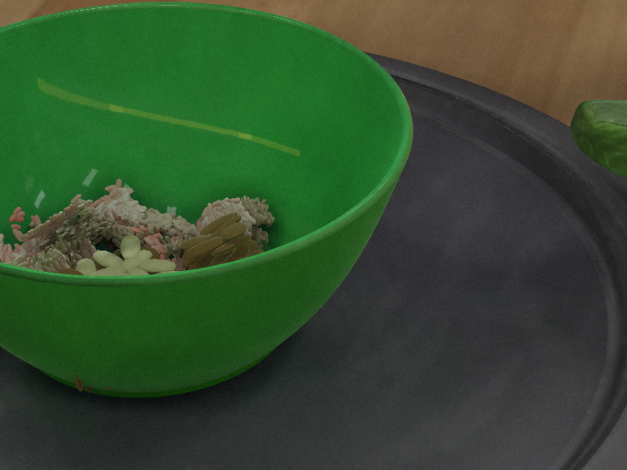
Of the two, the spot at (167, 298) and the spot at (227, 218), which is closest to the camera? -> The spot at (167, 298) is closer to the camera.
What's the depth of the spot at (584, 208) in this frame? -> The spot at (584, 208) sits about 0.622 m away.
From where this photo was taken, how far away is the spot at (535, 308)? -> Approximately 0.579 m.
Depth estimate for the spot at (513, 353), please. -> The camera is 0.560 m from the spot at (513, 353).
Where along the depth axis is the spot at (95, 447), counting from the camera? -> Estimated at 0.525 m.
What depth would a depth sensor at the camera report for the spot at (224, 394)? -> Somewhere near 0.545 m.
